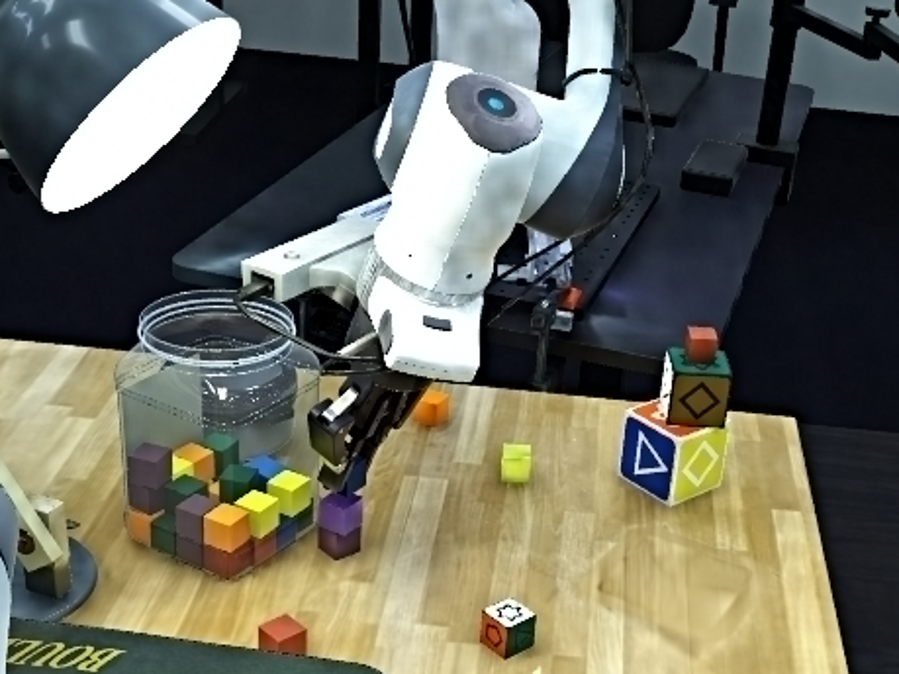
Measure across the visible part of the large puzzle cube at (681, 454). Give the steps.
Real span ≈ 9.6 cm
Edges: (621, 445), (724, 461)
Apparent span = √((724 - 621)² + (461 - 445)²) = 104 px
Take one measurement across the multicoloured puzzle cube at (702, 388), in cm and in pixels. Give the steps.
Real span ≈ 6.4 cm
Edges: (662, 385), (730, 391)
Apparent span = √((730 - 662)² + (391 - 385)²) = 68 px
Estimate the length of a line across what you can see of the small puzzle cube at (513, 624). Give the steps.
Real span ≈ 4.8 cm
Edges: (479, 642), (534, 614)
Apparent span = √((534 - 479)² + (642 - 614)²) = 62 px
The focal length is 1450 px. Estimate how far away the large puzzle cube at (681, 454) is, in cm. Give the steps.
Depth = focal length · real span / apparent span = 1450 · 9.6 / 104 = 133.8 cm
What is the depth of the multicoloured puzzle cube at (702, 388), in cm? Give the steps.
Depth = focal length · real span / apparent span = 1450 · 6.4 / 68 = 136.5 cm
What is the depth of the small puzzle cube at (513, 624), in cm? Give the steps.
Depth = focal length · real span / apparent span = 1450 · 4.8 / 62 = 112.3 cm
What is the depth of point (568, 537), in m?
1.252
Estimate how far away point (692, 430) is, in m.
1.302
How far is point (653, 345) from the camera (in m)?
1.524
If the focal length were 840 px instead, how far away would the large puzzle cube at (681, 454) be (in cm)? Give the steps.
Depth = focal length · real span / apparent span = 840 · 9.6 / 104 = 77.5 cm
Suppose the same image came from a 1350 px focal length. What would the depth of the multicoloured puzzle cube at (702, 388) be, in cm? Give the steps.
Depth = focal length · real span / apparent span = 1350 · 6.4 / 68 = 127.1 cm
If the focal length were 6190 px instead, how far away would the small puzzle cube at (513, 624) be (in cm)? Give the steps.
Depth = focal length · real span / apparent span = 6190 · 4.8 / 62 = 479.2 cm
